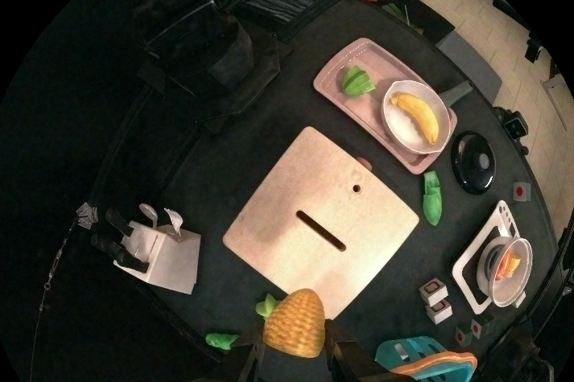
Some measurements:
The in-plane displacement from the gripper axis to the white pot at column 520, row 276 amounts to 407 mm to the right and 49 mm down.
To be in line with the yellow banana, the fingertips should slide 192 mm to the right.
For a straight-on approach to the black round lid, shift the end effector 293 mm to the right and 112 mm up.
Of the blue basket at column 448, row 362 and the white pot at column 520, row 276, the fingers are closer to the blue basket.
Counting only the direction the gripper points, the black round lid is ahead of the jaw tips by 167 mm.
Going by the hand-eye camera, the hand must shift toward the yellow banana up.
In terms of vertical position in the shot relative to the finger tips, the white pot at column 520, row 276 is further up.
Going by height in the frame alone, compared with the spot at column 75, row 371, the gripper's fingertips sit higher.
